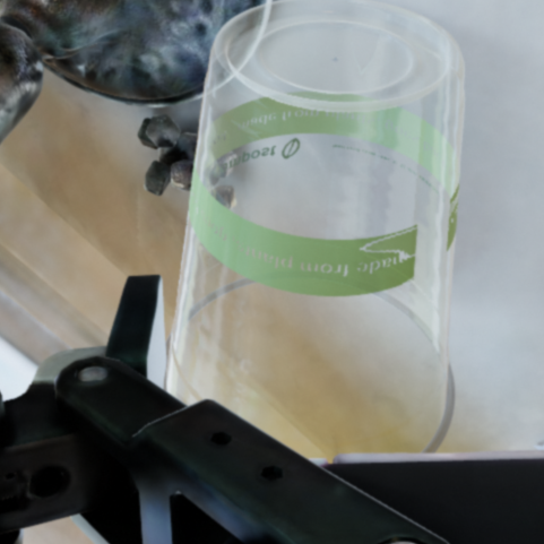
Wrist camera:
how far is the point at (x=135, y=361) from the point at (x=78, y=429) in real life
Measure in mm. 16mm
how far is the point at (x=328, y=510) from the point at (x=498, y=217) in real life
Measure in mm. 155mm
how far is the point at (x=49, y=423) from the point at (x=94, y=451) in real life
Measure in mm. 8mm
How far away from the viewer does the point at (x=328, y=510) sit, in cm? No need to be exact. 8cm
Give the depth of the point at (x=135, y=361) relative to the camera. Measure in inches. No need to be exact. 5in
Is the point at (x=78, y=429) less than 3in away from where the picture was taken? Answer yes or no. no
